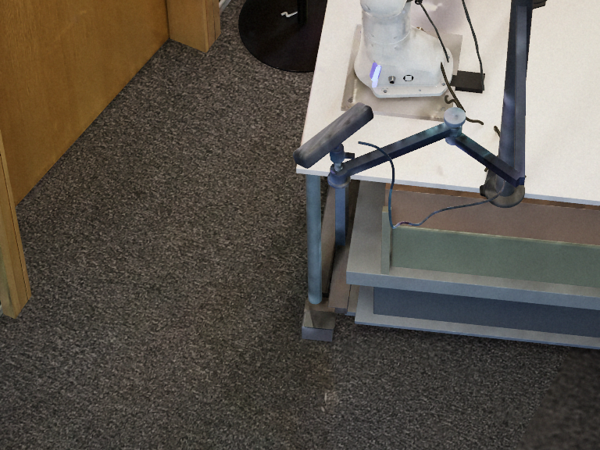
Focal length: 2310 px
What's the depth to pixel x=341, y=27? Answer: The camera is 5.36 m from pixel x=341, y=27.
Guess how far pixel x=578, y=125 is from the lens. Answer: Its depth is about 5.18 m.
Distance of pixel x=334, y=84 relative to pixel x=443, y=222? Answer: About 0.41 m, straight-line.
Of pixel x=135, y=87 and pixel x=334, y=84, which has the smaller depth? Answer: The nearer one is pixel x=334, y=84.
What's the distance between pixel x=135, y=87 and pixel x=389, y=181? Answer: Best guess: 1.29 m.
How far away from the viewer does pixel x=443, y=222 sit? Answer: That's 5.34 m.
I'd like to know the distance between pixel x=480, y=167 and pixel x=578, y=125. Answer: The distance is about 0.25 m.
How far away from the viewer does pixel x=389, y=181 sit? Answer: Maybe 5.11 m.
